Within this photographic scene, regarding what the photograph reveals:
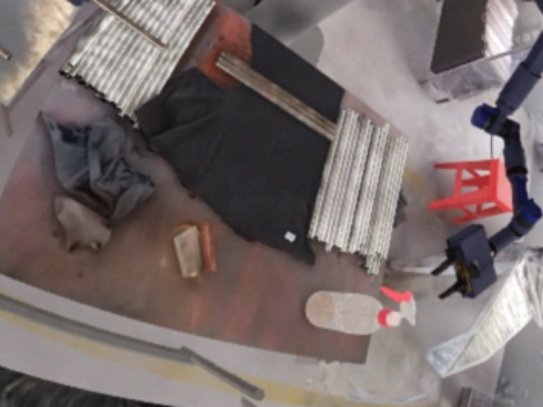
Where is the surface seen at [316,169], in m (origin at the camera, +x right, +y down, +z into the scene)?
(0.107, -0.081, 0.967)

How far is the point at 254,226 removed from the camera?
2.821 ft

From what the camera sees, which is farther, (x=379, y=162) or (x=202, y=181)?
(x=379, y=162)

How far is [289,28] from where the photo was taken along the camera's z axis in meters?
1.134

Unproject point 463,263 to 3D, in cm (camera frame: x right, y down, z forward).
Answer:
(40.7, 13.3, 79.1)

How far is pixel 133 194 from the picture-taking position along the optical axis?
2.320ft

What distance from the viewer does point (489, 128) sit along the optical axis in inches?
40.38

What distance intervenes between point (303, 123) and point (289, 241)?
286mm

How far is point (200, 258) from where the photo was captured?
775 millimetres

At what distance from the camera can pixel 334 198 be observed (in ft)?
3.149

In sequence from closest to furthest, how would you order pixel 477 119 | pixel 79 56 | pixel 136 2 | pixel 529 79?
pixel 79 56
pixel 136 2
pixel 529 79
pixel 477 119

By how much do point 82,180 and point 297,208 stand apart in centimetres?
47.9

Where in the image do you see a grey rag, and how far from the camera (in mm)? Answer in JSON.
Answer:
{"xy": [77, 165], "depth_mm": 651}

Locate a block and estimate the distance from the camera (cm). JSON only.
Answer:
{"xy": [183, 246], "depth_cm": 76.0}

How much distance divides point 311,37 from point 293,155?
0.799 metres

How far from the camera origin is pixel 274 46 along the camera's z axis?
3.065ft

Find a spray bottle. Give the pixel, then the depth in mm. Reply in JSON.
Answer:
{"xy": [362, 318], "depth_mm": 761}

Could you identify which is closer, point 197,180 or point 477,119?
point 197,180

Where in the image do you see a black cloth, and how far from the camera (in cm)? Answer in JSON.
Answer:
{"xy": [269, 174], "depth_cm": 89.6}

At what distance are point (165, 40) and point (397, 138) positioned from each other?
2.224 feet

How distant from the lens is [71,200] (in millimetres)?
658
